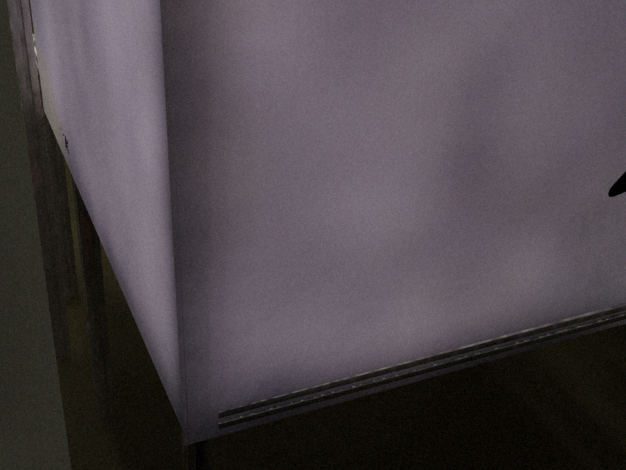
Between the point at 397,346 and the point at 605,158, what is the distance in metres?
0.364

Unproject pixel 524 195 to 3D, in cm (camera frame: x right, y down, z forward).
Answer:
(26.7, -5.0, 103.6)

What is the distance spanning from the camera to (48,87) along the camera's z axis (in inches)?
65.29

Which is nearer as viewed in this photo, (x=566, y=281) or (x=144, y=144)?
(x=144, y=144)

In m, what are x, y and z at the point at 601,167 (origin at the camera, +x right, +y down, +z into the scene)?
(0.376, -0.088, 1.069)

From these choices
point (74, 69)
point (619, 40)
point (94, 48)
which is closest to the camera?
point (619, 40)

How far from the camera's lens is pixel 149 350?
3.752 feet

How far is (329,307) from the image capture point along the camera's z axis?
994 millimetres

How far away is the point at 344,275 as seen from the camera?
97.6 cm

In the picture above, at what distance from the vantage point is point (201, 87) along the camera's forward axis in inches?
30.38

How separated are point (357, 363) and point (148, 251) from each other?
307mm

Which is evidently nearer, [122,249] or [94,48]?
[94,48]

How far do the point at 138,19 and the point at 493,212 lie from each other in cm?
49.0

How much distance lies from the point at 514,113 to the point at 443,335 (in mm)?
325

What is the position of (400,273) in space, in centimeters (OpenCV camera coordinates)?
(10.9, 4.7, 101.4)

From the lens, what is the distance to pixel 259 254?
90.5 cm

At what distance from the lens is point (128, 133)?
3.247 feet

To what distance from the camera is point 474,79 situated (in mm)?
905

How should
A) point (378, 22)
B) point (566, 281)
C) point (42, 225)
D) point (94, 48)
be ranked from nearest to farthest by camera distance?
point (378, 22) < point (94, 48) < point (566, 281) < point (42, 225)

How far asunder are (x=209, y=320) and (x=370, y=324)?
8.81 inches

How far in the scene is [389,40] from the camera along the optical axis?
833 millimetres

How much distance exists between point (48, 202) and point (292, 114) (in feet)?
3.975

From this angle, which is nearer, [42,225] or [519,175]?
[519,175]
